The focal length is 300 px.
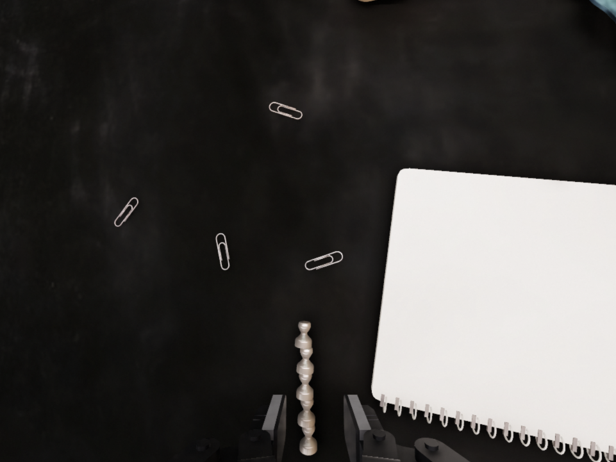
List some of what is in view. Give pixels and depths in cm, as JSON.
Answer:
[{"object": "white spiral notebook", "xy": [528, 255], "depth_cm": 17.5}]

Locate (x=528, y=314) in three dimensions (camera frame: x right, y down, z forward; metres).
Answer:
(0.127, 0.048, 0.172)

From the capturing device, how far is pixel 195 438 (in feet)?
0.666

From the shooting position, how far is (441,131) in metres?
0.197

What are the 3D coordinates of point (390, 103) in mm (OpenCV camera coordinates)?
(57, -88, 205)

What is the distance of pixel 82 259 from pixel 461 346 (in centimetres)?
27.4

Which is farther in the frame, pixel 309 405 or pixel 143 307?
pixel 143 307

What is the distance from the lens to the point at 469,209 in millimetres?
182

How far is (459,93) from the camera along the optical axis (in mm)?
198

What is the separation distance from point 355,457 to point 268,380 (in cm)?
8.8

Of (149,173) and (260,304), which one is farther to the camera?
(149,173)

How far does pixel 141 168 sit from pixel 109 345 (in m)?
0.134

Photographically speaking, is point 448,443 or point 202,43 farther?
point 202,43

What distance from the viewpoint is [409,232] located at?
7.36 inches

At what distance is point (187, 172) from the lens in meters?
0.225

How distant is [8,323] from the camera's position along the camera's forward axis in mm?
236

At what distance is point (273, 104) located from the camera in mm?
219

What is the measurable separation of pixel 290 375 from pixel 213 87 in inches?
8.55
